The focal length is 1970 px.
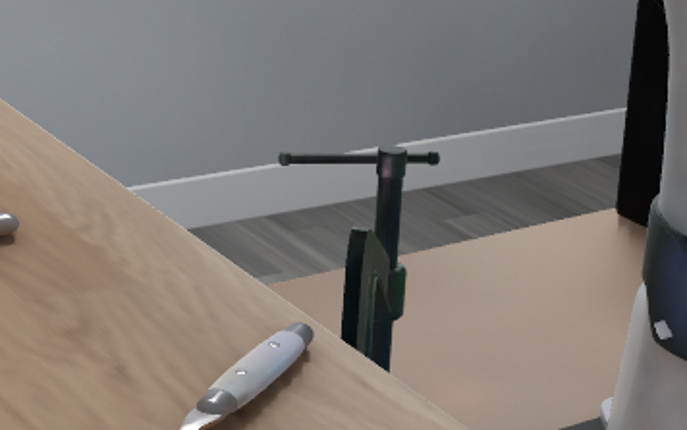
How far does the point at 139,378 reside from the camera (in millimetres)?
721

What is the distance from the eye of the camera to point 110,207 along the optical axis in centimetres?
87.6

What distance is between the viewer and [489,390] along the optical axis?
3.481ft

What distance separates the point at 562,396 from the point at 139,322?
0.357 m

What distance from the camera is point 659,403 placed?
2.928ft

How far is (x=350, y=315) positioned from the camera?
94.7cm

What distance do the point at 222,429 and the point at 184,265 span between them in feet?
0.472

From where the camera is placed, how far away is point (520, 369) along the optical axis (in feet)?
3.569

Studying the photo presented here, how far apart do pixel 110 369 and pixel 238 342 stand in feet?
0.181

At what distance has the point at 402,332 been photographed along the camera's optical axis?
112.4cm

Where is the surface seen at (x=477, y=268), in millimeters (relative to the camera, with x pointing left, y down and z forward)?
(-82, 33, 1218)

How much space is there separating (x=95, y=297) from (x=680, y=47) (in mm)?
273

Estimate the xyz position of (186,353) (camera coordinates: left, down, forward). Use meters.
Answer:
(0.059, 0.052, 0.744)

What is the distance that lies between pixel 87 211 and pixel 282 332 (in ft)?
0.534

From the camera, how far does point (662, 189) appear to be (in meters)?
0.885

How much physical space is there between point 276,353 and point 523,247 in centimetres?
55.1

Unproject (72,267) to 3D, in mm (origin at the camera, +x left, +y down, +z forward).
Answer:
(112, 22, 811)

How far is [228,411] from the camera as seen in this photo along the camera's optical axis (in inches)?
26.90
